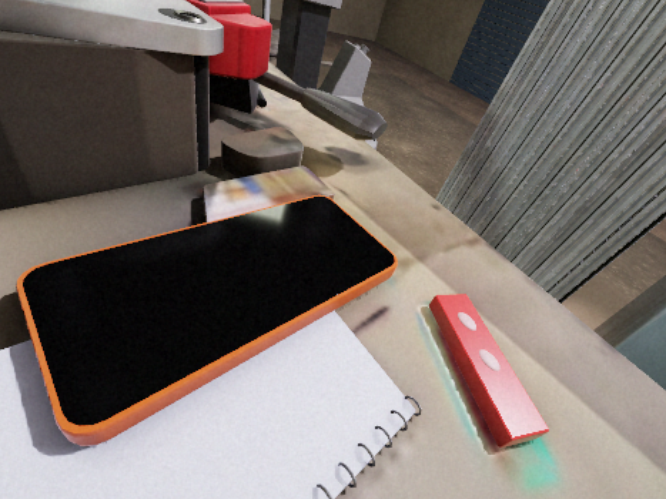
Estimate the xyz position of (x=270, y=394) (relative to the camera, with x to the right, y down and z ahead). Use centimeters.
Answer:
(-2.2, 5.4, 12.4)

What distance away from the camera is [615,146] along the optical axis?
0.654 m

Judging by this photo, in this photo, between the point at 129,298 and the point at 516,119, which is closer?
the point at 129,298

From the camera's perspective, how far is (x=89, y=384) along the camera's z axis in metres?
0.105

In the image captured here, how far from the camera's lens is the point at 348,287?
158 mm

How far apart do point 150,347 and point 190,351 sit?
1.3 centimetres

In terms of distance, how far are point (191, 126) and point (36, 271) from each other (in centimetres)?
11.1

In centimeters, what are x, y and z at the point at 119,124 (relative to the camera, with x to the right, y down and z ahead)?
(-10.8, -6.4, 17.3)

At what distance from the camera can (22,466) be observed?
96 millimetres

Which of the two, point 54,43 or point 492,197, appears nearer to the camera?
point 54,43

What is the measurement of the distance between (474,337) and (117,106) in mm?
213

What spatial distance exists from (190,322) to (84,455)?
0.149ft

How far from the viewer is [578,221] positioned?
745 millimetres

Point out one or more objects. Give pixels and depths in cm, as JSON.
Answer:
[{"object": "small red block", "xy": [482, 375], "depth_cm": 14.3}, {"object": "black smartphone", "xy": [236, 283], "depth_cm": 14.5}]

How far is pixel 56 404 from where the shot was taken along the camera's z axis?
10.0 centimetres

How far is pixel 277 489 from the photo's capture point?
10.3 centimetres

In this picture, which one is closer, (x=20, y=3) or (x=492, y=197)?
(x=20, y=3)

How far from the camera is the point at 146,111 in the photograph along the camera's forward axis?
177 millimetres
